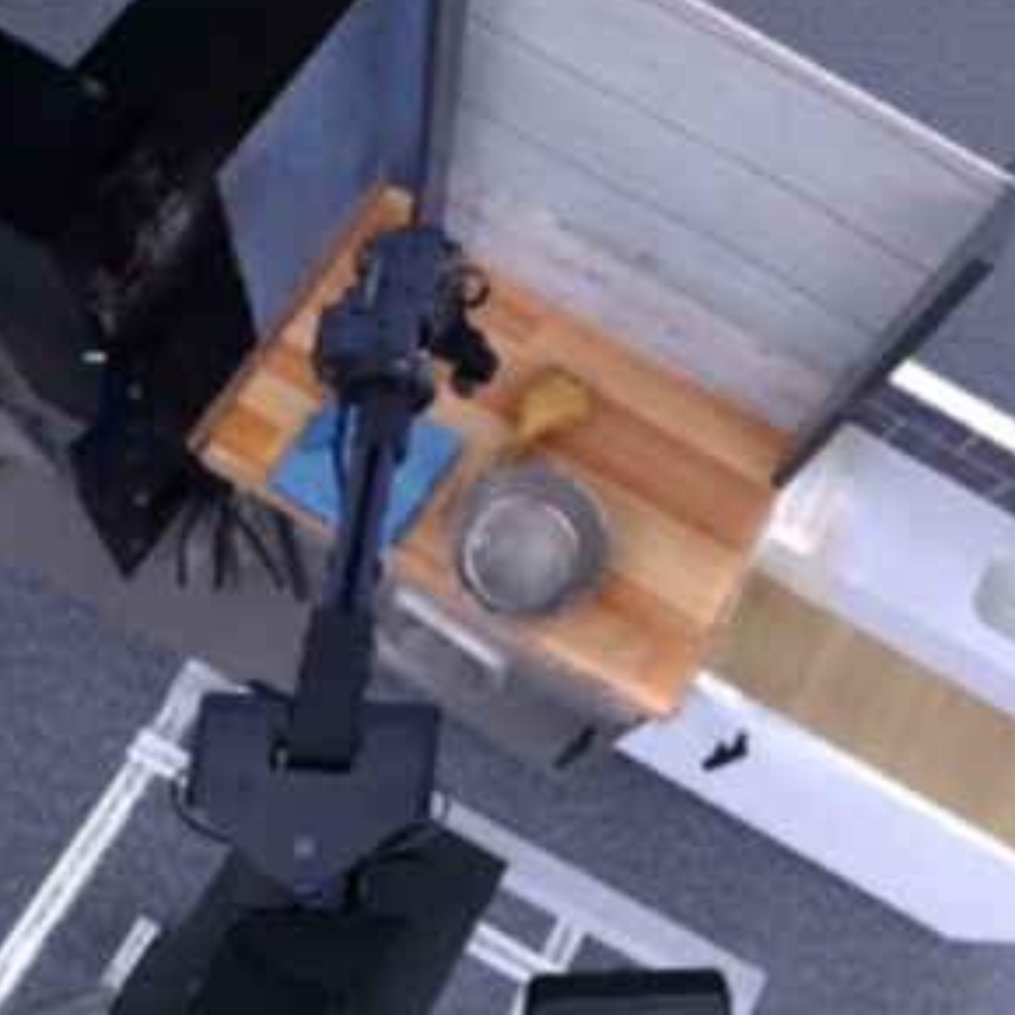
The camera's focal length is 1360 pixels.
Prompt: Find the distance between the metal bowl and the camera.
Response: 1.036 m.

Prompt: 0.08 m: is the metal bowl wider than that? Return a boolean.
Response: True

